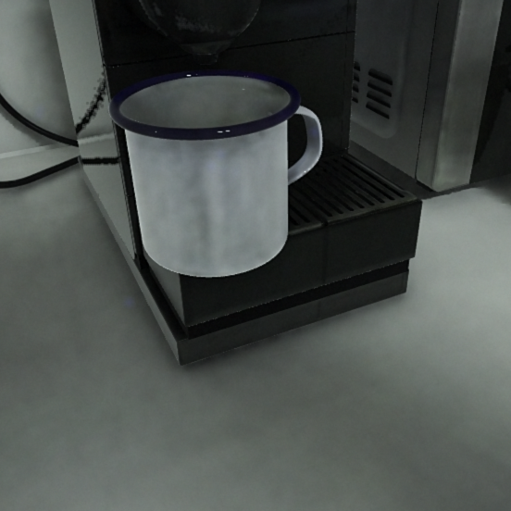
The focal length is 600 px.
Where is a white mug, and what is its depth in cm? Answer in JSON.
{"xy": [207, 225], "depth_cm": 28.5}
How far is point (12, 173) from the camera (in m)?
0.61
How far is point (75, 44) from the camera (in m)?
0.41
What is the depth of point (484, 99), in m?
0.48
